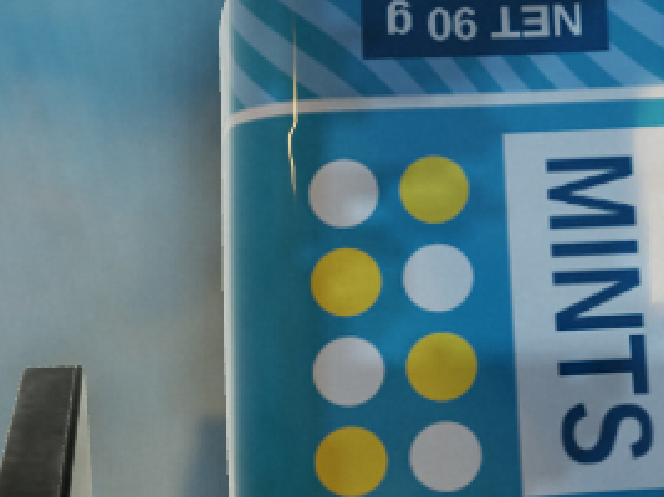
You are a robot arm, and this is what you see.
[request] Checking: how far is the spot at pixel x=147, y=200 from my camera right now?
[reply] about 191 mm
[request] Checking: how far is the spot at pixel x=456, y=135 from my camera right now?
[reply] about 156 mm
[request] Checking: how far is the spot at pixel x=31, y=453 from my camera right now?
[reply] about 133 mm
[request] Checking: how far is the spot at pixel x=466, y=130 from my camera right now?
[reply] about 156 mm
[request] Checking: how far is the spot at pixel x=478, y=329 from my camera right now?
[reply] about 154 mm
